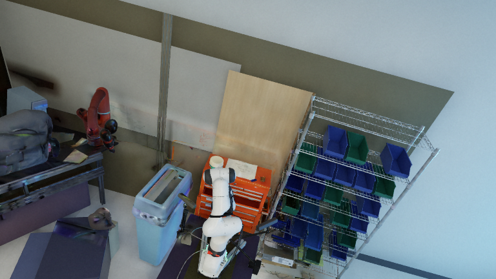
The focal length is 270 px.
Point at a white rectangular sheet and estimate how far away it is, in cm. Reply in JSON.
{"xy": [242, 169], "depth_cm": 247.1}
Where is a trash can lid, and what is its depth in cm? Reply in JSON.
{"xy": [169, 204], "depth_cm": 216.3}
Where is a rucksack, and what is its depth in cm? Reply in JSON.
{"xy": [19, 149], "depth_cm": 210.7}
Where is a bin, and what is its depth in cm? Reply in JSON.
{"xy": [334, 146], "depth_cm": 221.8}
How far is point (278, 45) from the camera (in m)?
2.043
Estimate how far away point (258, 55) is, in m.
2.104
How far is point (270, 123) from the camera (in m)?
2.383
